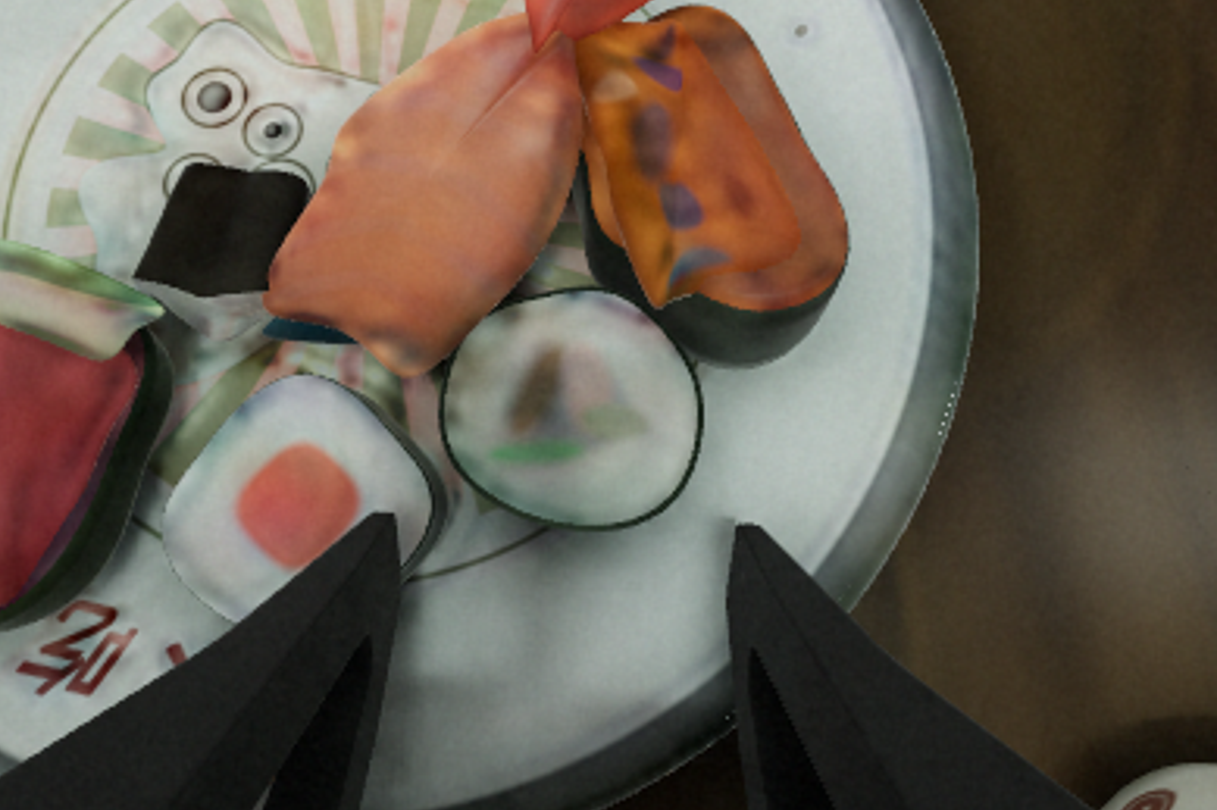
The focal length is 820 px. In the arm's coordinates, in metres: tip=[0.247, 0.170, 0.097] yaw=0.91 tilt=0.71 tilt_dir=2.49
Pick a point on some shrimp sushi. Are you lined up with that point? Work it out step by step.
Shrimp sushi: at (458, 186)
Going straight down, the gripper lands at: (567, 546)
Gap right in the image ~ -0.016 m
Gap up in the image ~ 0.048 m
Image right, in the arm's axes = (cos(yaw), sin(yaw)) = (cos(0.91), sin(0.91)) = (0.614, 0.790)
Image up, in the arm's axes = (-sin(yaw), cos(yaw)) = (-0.790, 0.614)
Move = gap right * image right + gap up * image up = -0.016 * (0.614, 0.790) + 0.048 * (-0.790, 0.614) = (-0.048, 0.017) m
Goal = tip + move = (0.247, 0.170) + (-0.048, 0.017) = (0.199, 0.187) m
Length of the move = sqrt((-0.048)**2 + 0.017**2) = 0.051 m
Lined up (within 0.02 m)? 0.051 >= 0.02, so no
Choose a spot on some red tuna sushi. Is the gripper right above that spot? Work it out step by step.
Red tuna sushi: at (20, 401)
Going straight down, the gripper lands at: (567, 546)
Gap right in the image ~ -0.073 m
Gap up in the image ~ 0.017 m
Image right, in the arm's axes = (cos(yaw), sin(yaw)) = (cos(0.91), sin(0.91)) = (0.614, 0.790)
Image up, in the arm's axes = (-sin(yaw), cos(yaw)) = (-0.790, 0.614)
Move = gap right * image right + gap up * image up = -0.073 * (0.614, 0.790) + 0.017 * (-0.790, 0.614) = (-0.058, -0.047) m
Goal = tip + move = (0.247, 0.170) + (-0.058, -0.047) = (0.189, 0.123) m
Length of the move = sqrt((-0.058)**2 + (-0.047)**2) = 0.075 m
Lined up (within 0.02 m)? 0.075 >= 0.02, so no
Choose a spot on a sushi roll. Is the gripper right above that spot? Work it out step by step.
Sushi roll: at (561, 379)
Going straight down, the gripper lands at: (567, 546)
Gap right in the image ~ -0.001 m
Gap up in the image ~ 0.024 m
Image right, in the arm's axes = (cos(yaw), sin(yaw)) = (cos(0.91), sin(0.91)) = (0.614, 0.790)
Image up, in the arm's axes = (-sin(yaw), cos(yaw)) = (-0.790, 0.614)
Move = gap right * image right + gap up * image up = -0.001 * (0.614, 0.790) + 0.024 * (-0.790, 0.614) = (-0.020, 0.014) m
Goal = tip + move = (0.247, 0.170) + (-0.020, 0.014) = (0.227, 0.184) m
Length of the move = sqrt((-0.020)**2 + 0.014**2) = 0.024 m
Lined up (within 0.02 m)? 0.024 >= 0.02, so no
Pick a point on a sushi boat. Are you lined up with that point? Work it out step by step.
Sushi boat: at (711, 211)
Going straight down, the gripper lands at: (567, 546)
Gap right in the image ~ 0.018 m
Gap up in the image ~ 0.044 m
Image right, in the arm's axes = (cos(yaw), sin(yaw)) = (cos(0.91), sin(0.91)) = (0.614, 0.790)
Image up, in the arm's axes = (-sin(yaw), cos(yaw)) = (-0.790, 0.614)
Move = gap right * image right + gap up * image up = 0.018 * (0.614, 0.790) + 0.044 * (-0.790, 0.614) = (-0.024, 0.041) m
Goal = tip + move = (0.247, 0.170) + (-0.024, 0.041) = (0.223, 0.211) m
Length of the move = sqrt((-0.024)**2 + 0.041**2) = 0.048 m
Lined up (within 0.02 m)? 0.048 >= 0.02, so no
